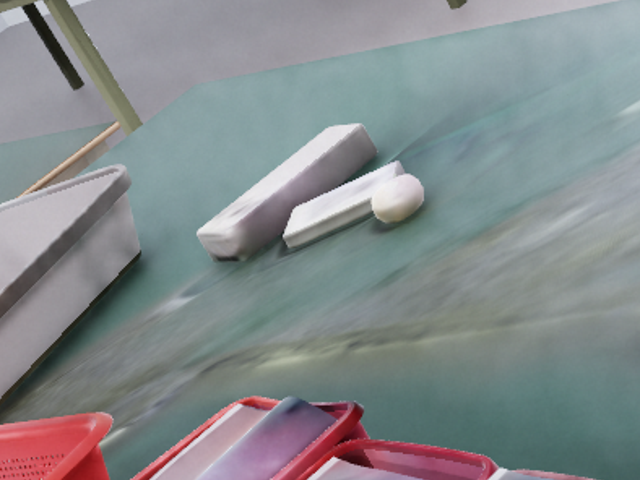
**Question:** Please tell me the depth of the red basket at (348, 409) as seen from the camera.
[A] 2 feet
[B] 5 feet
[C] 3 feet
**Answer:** [C] 3 feet

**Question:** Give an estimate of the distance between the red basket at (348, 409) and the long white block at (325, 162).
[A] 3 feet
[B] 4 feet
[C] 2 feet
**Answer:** [C] 2 feet

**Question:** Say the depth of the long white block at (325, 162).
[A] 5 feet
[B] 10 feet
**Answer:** [A] 5 feet

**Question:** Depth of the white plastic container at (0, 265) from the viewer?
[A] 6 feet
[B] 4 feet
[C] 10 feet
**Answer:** [A] 6 feet

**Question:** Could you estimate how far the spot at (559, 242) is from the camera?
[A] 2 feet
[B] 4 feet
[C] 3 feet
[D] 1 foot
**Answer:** [B] 4 feet

